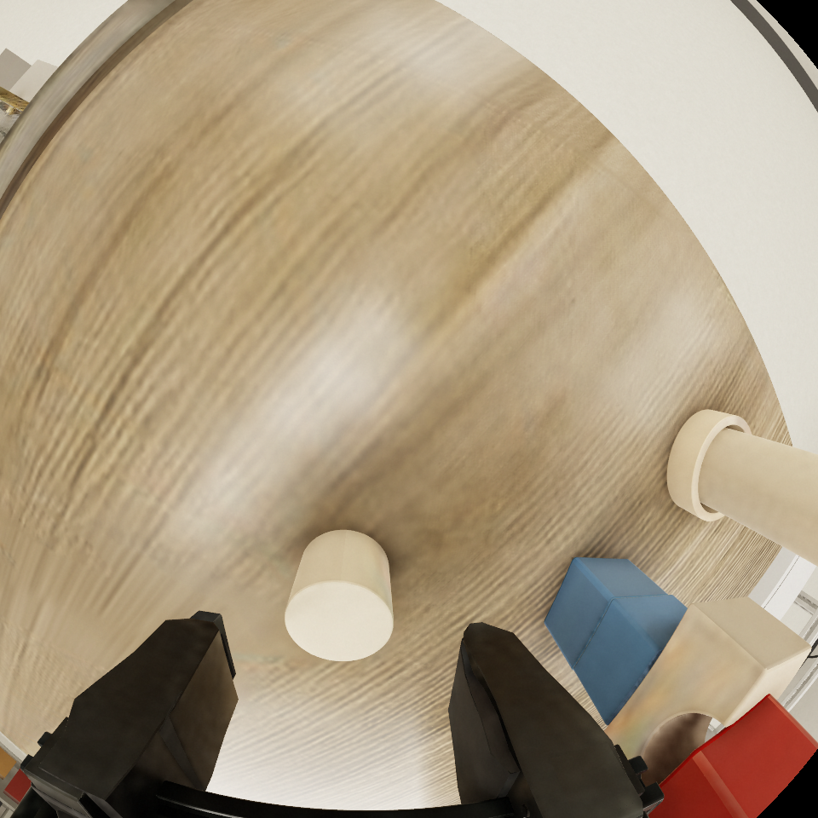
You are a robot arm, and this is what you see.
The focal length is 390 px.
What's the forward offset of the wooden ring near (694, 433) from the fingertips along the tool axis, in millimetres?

Around 38 millimetres forward.

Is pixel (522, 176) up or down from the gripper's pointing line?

It's up in the gripper's frame.

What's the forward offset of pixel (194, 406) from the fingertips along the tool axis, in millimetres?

Around 48 millimetres forward.

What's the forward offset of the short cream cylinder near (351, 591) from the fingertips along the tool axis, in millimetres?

Around 17 millimetres forward.

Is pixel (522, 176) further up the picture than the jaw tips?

Yes.

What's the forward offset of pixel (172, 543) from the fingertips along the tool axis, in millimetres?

Around 48 millimetres forward.

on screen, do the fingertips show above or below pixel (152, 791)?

The fingertips appear above pixel (152, 791) in the picture.

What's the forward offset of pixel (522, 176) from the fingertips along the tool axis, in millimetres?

Around 47 millimetres forward.

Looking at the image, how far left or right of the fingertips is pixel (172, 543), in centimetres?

I'd say 6.2 centimetres left.

